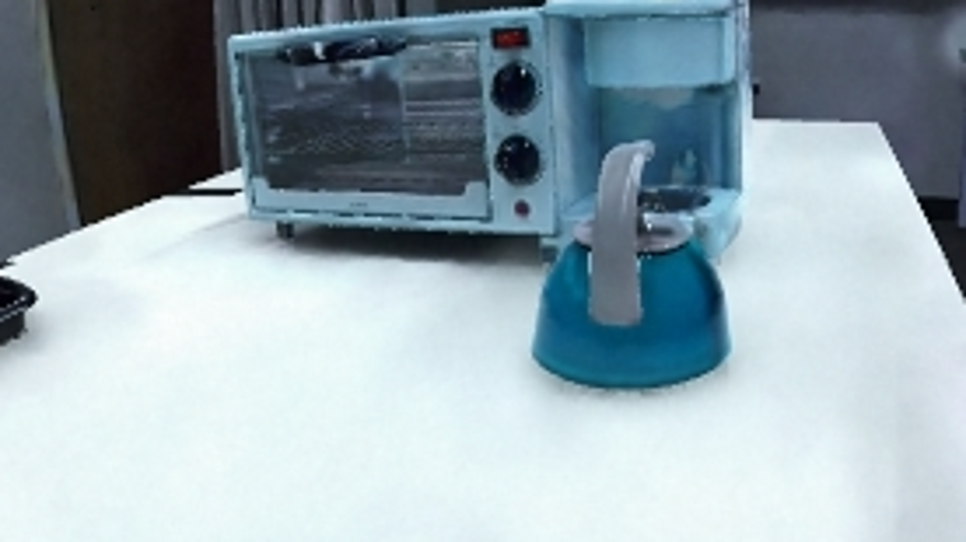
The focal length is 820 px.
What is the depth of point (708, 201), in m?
0.645
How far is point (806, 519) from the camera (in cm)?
32.0
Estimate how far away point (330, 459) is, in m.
0.391
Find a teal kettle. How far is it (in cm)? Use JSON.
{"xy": [579, 309], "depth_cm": 45.2}
